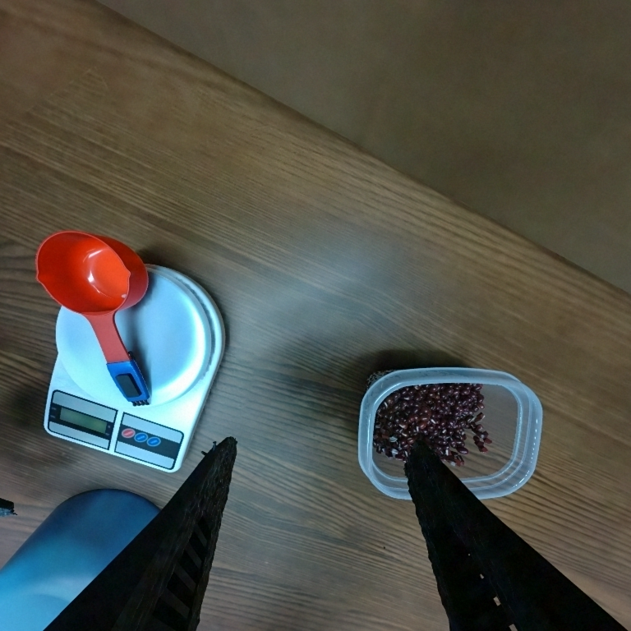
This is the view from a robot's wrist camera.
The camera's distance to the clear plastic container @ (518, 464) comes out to 18.6 centimeters.
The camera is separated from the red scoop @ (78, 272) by 17.1 centimeters.
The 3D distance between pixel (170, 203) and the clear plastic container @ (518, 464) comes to 44.1 centimeters.
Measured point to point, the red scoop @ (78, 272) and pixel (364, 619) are 55.0 centimeters apart.
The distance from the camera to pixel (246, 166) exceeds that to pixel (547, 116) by 8.4 centimeters.
